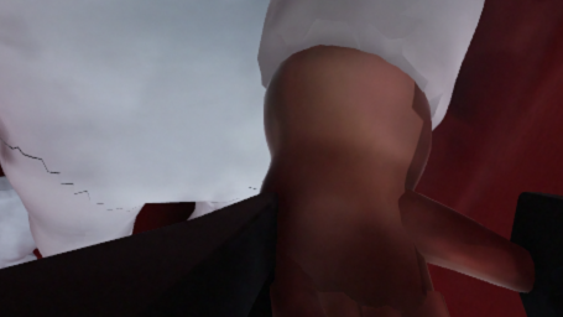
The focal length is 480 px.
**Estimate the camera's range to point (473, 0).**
4.0 in

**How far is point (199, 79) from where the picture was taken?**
6.6 in

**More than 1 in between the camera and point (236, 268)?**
yes

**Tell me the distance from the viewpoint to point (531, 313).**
3.0 in

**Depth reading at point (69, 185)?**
7.8 in

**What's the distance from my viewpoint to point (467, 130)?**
10.7 in

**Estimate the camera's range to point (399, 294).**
2.9 in

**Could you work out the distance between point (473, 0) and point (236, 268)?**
3.4 in

